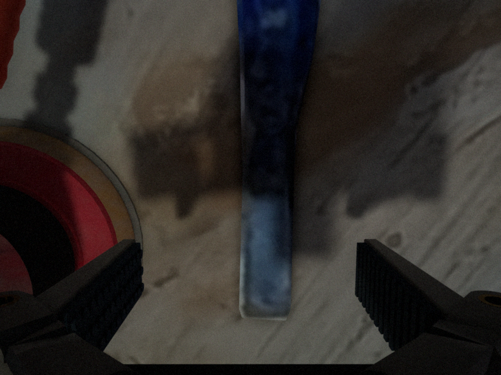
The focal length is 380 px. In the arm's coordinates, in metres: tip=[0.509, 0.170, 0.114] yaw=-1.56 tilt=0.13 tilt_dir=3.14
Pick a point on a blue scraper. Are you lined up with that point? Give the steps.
Blue scraper: at (282, 47)
Spot straight below the gripper: (250, 218)
Gap right in the picture ≈ 0.014 m
Gap up in the picture ≈ 0.079 m
Picture right, in the arm's axes = (cos(yaw), sin(yaw)) = (cos(-1.56), sin(-1.56)) = (0.011, -1.000)
Picture up, in the arm's axes = (-sin(yaw), cos(yaw)) = (1.000, 0.011)
Move = gap right × picture right + gap up × picture up = 0.014 × (0.011, -1.000) + 0.079 × (1.000, 0.011) = (0.079, -0.013) m
Goal = tip + move = (0.509, 0.170) + (0.079, -0.013) = (0.588, 0.157) m
Length of the move = √(0.079² + (-0.013)²) = 0.080 m
Lined up (within 0.02 m)? 0.080 ≥ 0.02, so no
